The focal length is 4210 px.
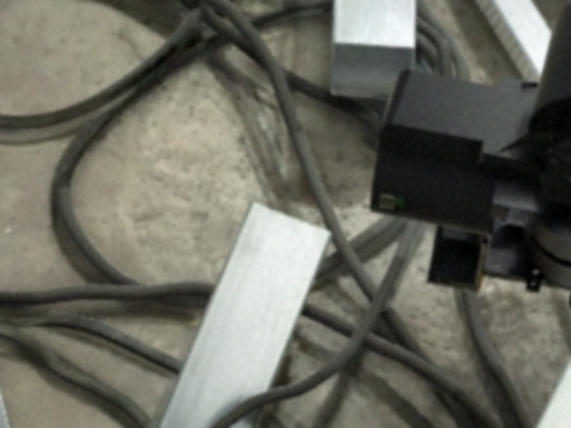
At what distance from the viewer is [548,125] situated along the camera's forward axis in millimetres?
1926

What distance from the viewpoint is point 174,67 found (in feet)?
8.31

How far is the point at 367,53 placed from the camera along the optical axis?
8.221 feet

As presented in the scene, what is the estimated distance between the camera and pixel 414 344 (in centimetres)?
240.2

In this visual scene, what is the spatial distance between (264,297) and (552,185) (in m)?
0.43

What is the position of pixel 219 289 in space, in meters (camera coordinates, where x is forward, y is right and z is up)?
(2.337, -0.037, -0.042)

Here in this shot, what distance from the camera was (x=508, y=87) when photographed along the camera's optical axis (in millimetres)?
1989

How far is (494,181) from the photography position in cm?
198.2

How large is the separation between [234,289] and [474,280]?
264mm

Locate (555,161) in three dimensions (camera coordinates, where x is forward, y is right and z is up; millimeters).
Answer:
(1922, 123, 24)

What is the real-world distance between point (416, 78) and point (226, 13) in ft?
1.79

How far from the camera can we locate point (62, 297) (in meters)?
2.41

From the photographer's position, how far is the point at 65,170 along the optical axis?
247.7 cm
